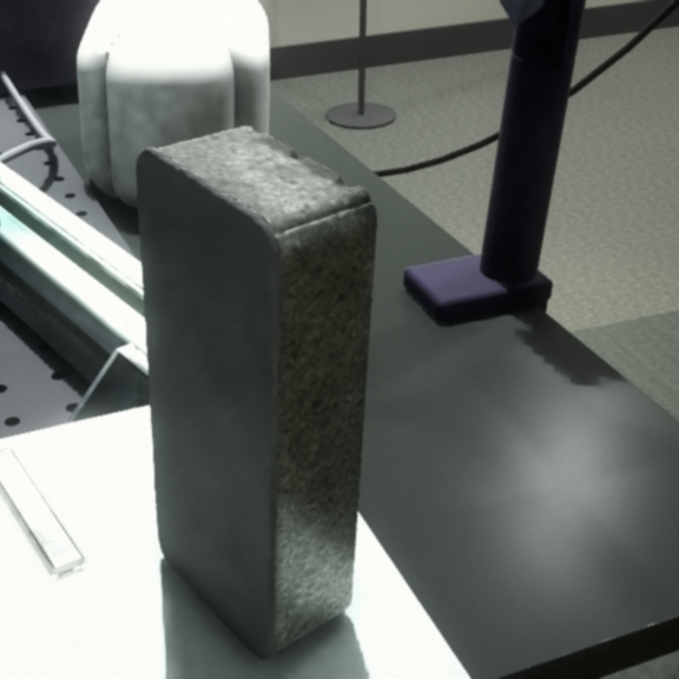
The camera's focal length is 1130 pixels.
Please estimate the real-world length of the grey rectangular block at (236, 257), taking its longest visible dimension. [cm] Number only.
12.9
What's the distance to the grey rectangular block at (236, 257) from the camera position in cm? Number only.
23.4
